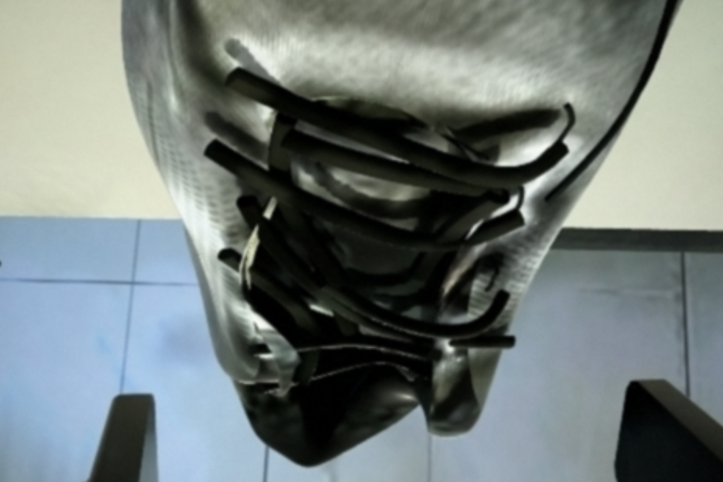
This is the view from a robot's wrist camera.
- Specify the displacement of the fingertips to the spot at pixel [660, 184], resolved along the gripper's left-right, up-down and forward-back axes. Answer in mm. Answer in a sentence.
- Move the gripper 137 mm to the right, 10 mm up and 162 mm forward.
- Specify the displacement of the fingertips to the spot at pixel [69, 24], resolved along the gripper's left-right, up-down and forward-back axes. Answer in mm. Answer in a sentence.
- Move the gripper 71 mm to the left, 69 mm up and 105 mm forward.
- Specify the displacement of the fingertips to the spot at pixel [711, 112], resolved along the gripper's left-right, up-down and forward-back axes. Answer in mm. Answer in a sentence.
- Move the gripper 123 mm to the right, 42 mm up and 111 mm forward.
